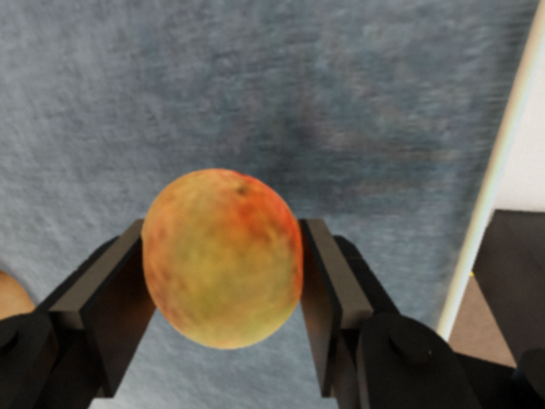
Question: How far does the camera sit from the orange red round fruit at pixel 223,262 in cm? Just the number.
Answer: 5.5

Question: Find the distance between pixel 356,79 and the camera. In cm, please. Just the number.
Answer: 9.1

Question: From where this photo was taken, how far away is pixel 407,143 in cm? Just the number.
Answer: 9.8

Question: How much distance separates the camera from pixel 36,165 in cm? Just the number.
Answer: 16.8

